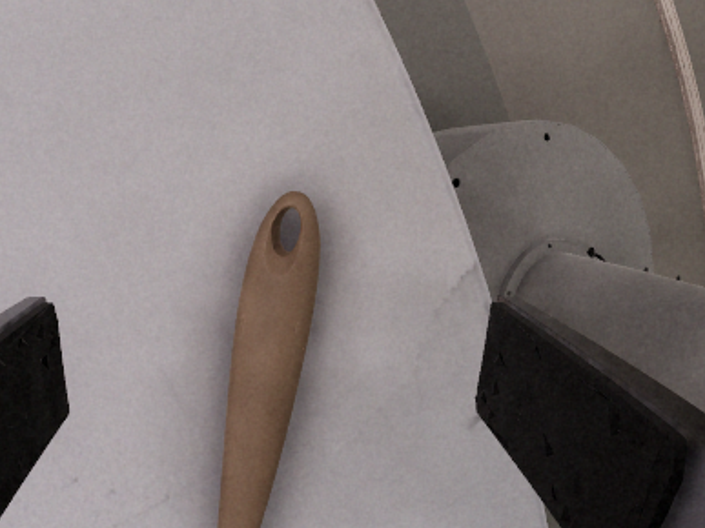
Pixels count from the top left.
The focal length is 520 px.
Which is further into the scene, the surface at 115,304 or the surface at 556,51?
the surface at 556,51
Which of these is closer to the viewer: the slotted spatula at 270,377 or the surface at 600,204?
the slotted spatula at 270,377
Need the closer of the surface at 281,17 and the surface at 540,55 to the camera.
the surface at 281,17
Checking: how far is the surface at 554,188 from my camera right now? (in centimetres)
~66.8 cm
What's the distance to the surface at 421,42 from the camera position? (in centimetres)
~86.0 cm
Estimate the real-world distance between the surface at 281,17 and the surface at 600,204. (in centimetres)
~67.3 cm
